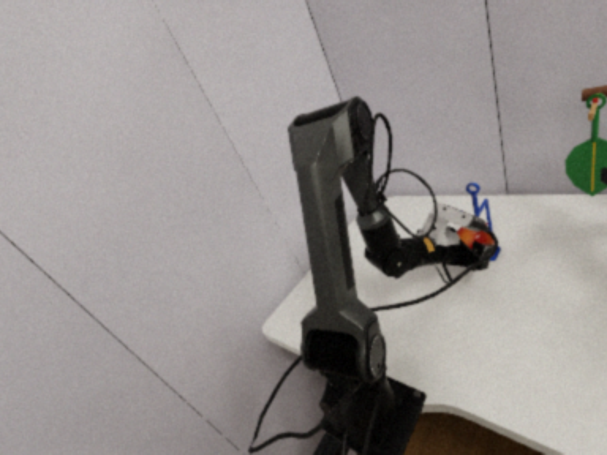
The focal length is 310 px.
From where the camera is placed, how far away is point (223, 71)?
681 mm

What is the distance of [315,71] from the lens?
0.860 metres

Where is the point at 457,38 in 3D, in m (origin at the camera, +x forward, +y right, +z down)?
(0.660, 0.335, -0.409)

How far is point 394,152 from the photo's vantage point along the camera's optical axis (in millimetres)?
934

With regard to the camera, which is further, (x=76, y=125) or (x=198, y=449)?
(x=198, y=449)

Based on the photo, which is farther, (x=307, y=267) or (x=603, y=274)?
(x=307, y=267)

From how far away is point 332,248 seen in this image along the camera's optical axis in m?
0.362

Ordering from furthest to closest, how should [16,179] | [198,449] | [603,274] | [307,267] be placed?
[307,267] → [198,449] → [603,274] → [16,179]

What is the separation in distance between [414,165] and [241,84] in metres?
0.531

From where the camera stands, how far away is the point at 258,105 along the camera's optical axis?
0.745 meters

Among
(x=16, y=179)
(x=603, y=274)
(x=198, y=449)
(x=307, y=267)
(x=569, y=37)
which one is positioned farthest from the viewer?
(x=307, y=267)

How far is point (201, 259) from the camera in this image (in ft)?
2.219

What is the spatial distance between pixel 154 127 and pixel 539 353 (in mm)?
751

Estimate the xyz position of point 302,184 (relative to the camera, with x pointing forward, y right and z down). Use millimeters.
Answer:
(365, 1, -51)

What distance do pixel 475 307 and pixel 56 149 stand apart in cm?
75.2

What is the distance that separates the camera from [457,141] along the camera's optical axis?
79.5 centimetres

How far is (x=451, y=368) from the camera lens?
499 millimetres

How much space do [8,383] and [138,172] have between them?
36.6cm

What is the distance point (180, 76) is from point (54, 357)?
532 mm

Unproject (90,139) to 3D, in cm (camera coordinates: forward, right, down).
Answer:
(53.3, -34.4, -14.3)

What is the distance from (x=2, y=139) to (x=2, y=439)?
434mm

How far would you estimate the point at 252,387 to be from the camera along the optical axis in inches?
31.07

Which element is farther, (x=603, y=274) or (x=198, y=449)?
(x=198, y=449)
